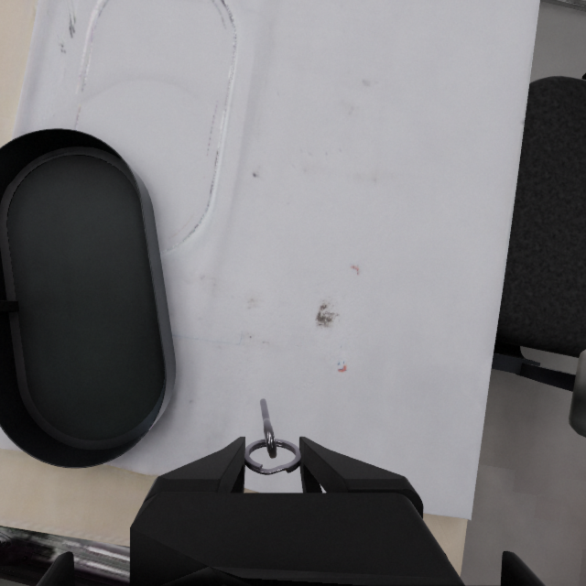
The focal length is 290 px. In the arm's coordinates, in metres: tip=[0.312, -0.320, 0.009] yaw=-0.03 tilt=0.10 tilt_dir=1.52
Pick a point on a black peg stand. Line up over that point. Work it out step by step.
Black peg stand: pixel (56, 403)
Where the gripper would land: (271, 444)
Offset right in the picture: about -0.201 m
Offset up in the picture: about -0.019 m (measured parallel to the ground, though from here the point appears above the landing spot)
Picture right, in the arm's axes = (cos(yaw), sin(yaw)) = (cos(-0.03), sin(-0.03)) = (1.000, -0.030)
Picture up, in the arm's axes = (-sin(yaw), cos(yaw)) = (0.030, 1.000)
Move = offset right * picture right + offset up * picture up = -0.201 * (1.000, -0.030) + (-0.019) * (0.030, 1.000) = (-0.202, -0.013) m
New position = tip + move = (0.312, -0.320) + (-0.202, -0.013) = (0.110, -0.333) m
Distance to move = sqrt((-0.202)^2 + (-0.013)^2) = 0.202 m
Lined up to begin with (within 0.02 m)? 0.202 >= 0.02, so no
